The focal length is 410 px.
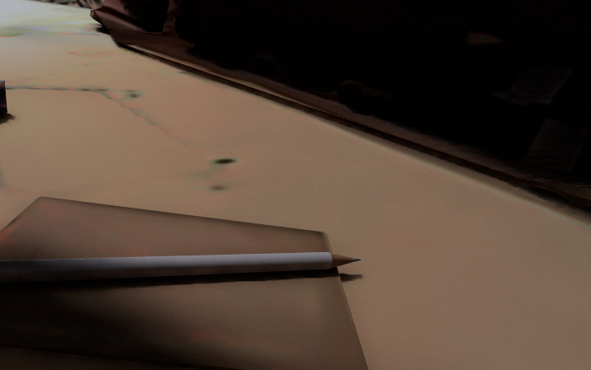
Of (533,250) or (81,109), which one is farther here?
(81,109)

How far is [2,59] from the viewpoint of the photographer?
352 millimetres

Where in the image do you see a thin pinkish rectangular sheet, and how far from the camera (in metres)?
(286, 311), 0.149 metres

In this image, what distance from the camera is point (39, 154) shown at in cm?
21.3

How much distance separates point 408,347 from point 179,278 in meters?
0.09

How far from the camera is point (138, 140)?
26.4cm

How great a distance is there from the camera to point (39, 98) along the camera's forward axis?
0.29 meters

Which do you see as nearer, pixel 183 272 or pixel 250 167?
pixel 183 272

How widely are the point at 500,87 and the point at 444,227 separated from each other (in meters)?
0.24

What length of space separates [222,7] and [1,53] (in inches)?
9.63

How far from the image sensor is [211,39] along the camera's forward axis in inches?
21.02

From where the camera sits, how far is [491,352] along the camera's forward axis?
6.45 inches

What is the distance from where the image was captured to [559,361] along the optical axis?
0.17 meters

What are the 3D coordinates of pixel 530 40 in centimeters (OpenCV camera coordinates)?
(22.5, -13.8, 43.7)

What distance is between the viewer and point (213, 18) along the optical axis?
0.51m

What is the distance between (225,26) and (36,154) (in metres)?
0.36

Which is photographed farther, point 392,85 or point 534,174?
point 392,85

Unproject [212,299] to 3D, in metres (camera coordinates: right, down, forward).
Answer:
(-0.030, 0.041, 0.144)
